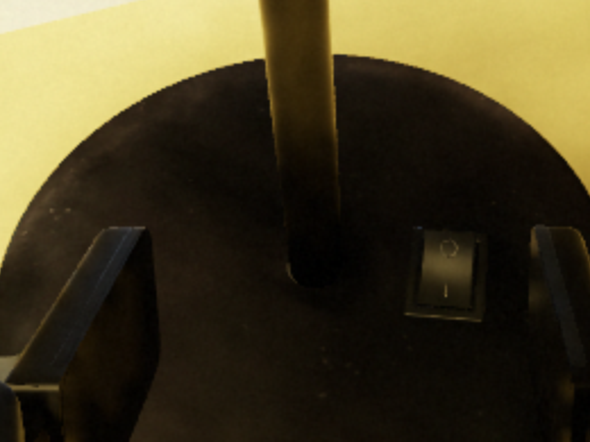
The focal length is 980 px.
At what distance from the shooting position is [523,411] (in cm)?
16.8

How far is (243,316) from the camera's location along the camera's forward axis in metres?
0.19

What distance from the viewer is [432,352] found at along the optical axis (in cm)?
17.7

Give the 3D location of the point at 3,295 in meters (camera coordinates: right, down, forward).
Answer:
(-0.054, 0.013, 0.194)

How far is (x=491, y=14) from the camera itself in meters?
0.28

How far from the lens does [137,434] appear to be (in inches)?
6.83

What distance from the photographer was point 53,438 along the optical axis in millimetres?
105

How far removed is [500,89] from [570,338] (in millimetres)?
165

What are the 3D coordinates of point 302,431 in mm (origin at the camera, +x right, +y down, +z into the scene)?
(2, 35, 170)

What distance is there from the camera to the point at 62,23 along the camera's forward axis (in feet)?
0.96

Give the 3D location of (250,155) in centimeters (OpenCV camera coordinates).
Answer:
(-0.9, -1.4, 21.1)

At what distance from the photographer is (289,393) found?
0.575ft

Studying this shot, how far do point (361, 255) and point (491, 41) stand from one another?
0.11 meters

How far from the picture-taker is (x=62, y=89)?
0.27 m
